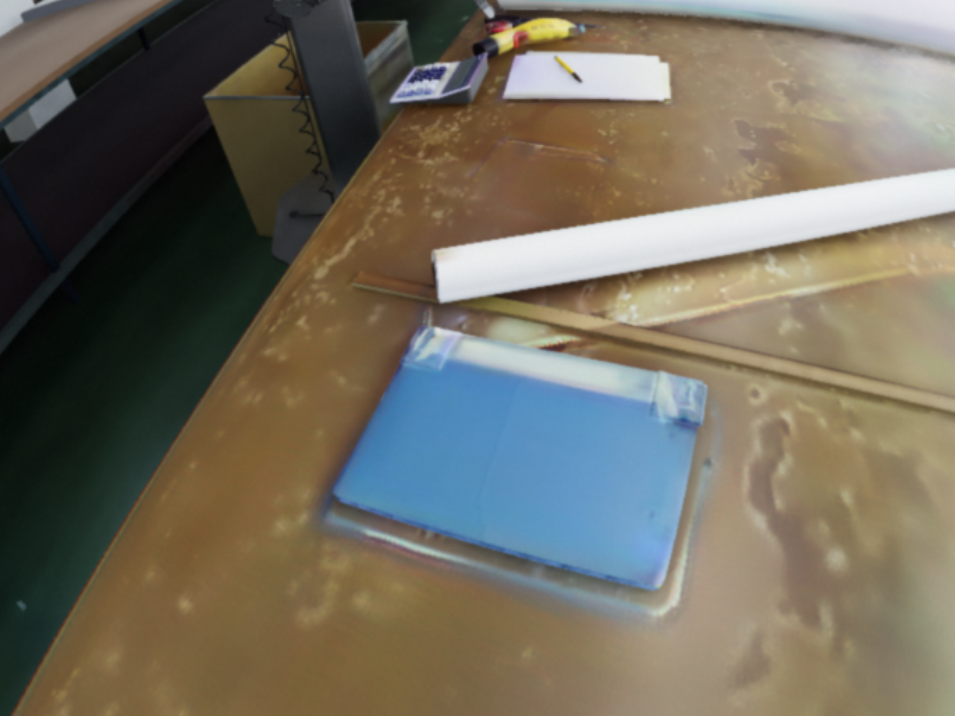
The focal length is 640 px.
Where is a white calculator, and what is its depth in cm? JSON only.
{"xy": [442, 82], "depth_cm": 114.3}
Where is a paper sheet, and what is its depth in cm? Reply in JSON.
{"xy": [614, 80], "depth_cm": 106.9}
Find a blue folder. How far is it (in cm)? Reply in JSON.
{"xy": [514, 456], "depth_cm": 56.5}
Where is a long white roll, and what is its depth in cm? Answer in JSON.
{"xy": [599, 251], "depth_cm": 67.8}
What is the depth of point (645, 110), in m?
0.983
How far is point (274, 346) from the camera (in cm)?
75.4
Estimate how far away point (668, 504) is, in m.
0.496
